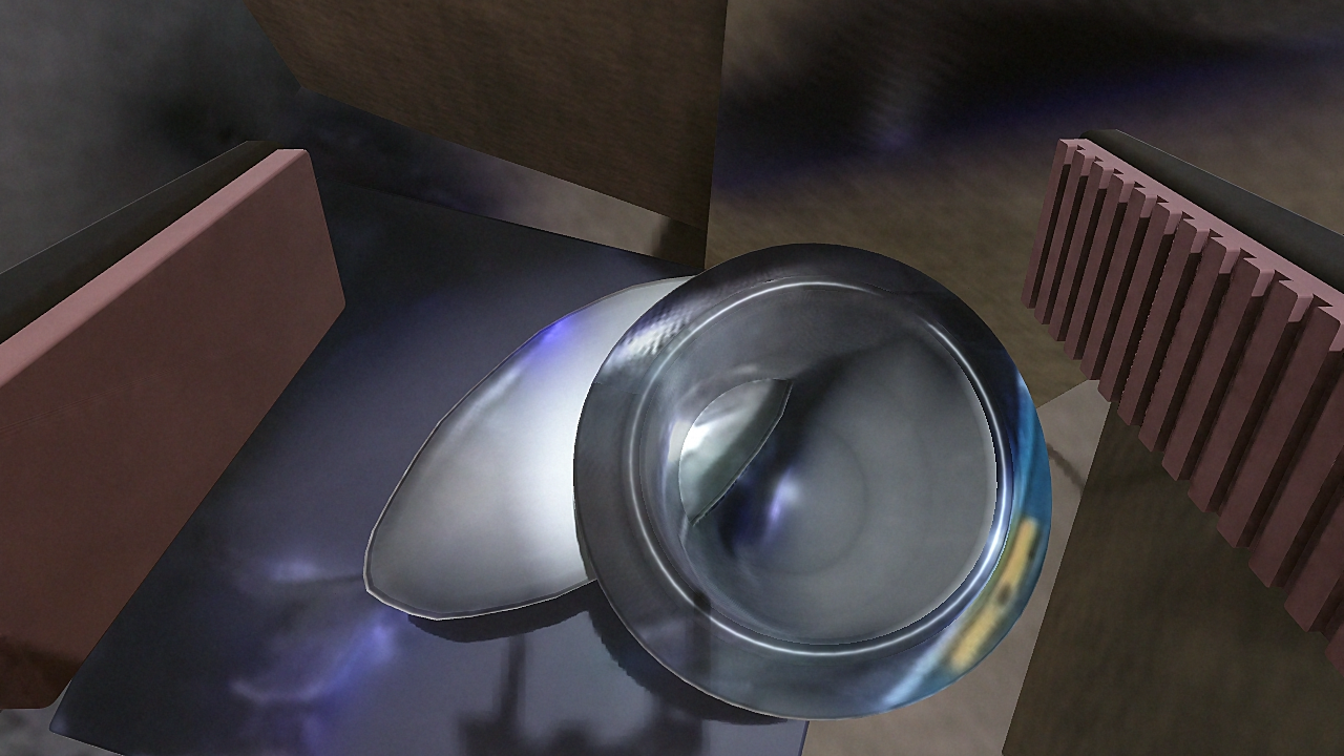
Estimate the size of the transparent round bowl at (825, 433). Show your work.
Physical span ≈ 34.1 cm
Opposite edges: (474, 385), (1047, 548)
Apparent span = √((1047 - 474)² + (548 - 385)²) = 596 px
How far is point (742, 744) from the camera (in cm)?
60.0
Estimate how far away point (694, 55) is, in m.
0.756
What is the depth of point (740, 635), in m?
0.403
